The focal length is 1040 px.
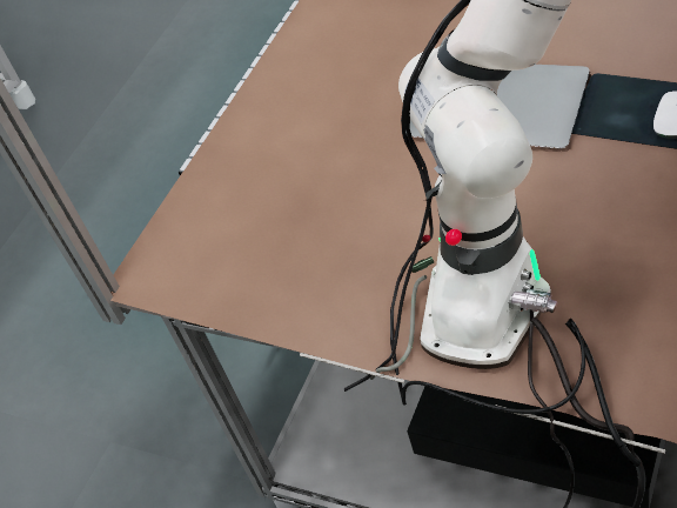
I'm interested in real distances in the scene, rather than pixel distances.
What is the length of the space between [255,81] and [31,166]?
66.6 centimetres

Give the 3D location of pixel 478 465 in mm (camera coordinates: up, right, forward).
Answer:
(-426, 283, 2094)

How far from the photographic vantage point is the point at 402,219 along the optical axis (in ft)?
5.769

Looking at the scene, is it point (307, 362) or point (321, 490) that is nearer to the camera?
point (321, 490)

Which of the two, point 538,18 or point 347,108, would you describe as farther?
point 347,108

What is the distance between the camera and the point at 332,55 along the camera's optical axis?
210.6 cm

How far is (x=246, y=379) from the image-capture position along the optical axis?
2.546 metres

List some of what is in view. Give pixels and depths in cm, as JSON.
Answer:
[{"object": "white computer mouse", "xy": [671, 107], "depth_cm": 175.8}]

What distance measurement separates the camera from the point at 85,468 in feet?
8.106

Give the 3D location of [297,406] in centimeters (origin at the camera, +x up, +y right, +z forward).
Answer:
(-34.1, -9.1, 232.5)

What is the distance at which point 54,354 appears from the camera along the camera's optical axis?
2.736 metres

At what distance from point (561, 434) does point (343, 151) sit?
0.697 m

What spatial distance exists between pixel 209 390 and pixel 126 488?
0.595m

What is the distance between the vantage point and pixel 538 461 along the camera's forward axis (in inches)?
78.55

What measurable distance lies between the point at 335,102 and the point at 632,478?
2.957ft

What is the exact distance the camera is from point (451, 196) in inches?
54.59

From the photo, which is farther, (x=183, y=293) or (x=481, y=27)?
(x=183, y=293)

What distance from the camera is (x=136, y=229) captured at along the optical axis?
299.2cm
